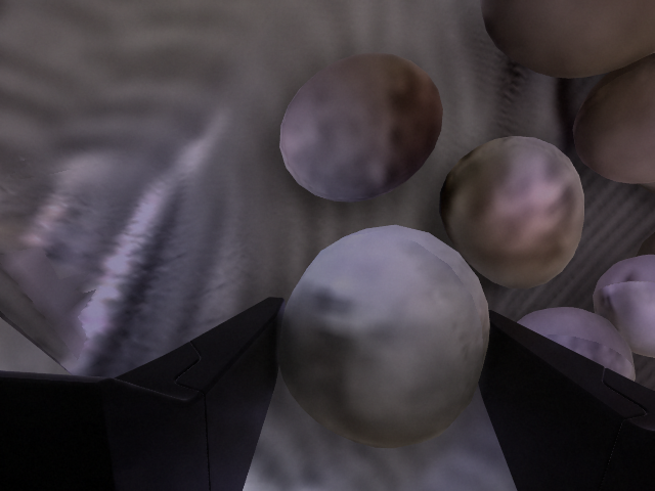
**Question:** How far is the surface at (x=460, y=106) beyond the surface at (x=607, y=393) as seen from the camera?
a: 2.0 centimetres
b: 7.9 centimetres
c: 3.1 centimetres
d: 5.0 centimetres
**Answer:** b

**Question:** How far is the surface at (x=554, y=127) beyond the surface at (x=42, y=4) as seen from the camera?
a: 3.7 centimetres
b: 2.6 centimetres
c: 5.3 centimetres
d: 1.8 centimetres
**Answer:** c

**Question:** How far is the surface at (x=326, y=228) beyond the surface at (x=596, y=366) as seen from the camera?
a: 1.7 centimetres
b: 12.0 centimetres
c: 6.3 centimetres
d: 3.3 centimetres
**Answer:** c

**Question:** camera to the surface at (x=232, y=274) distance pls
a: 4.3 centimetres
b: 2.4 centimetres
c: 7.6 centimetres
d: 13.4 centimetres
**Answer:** d

